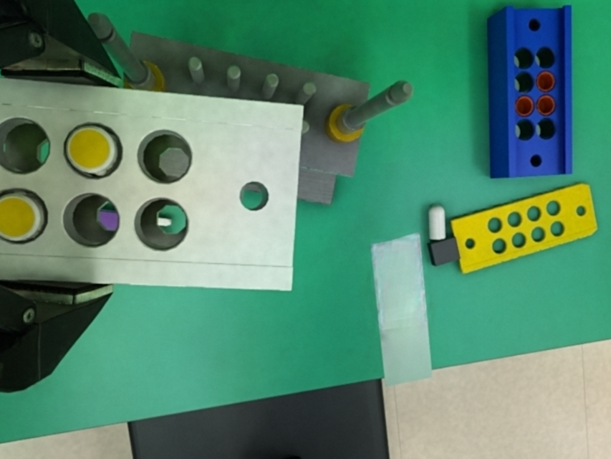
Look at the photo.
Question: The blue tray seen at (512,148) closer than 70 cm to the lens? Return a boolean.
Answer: True

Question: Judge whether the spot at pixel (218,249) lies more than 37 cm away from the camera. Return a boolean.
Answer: False

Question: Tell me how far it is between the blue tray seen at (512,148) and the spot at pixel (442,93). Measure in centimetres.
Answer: 8.1 cm

